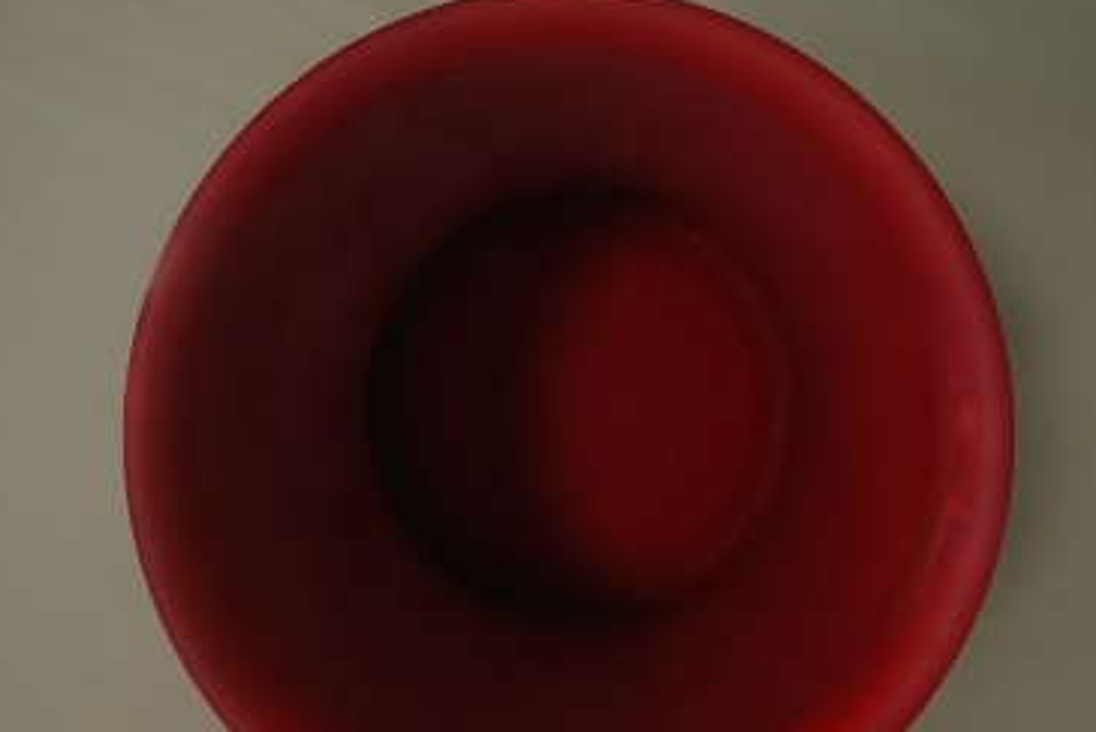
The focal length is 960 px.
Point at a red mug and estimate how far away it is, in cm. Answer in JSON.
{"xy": [552, 414], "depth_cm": 16.9}
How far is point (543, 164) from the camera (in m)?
0.154
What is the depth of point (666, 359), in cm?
17.0
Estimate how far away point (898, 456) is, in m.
0.112
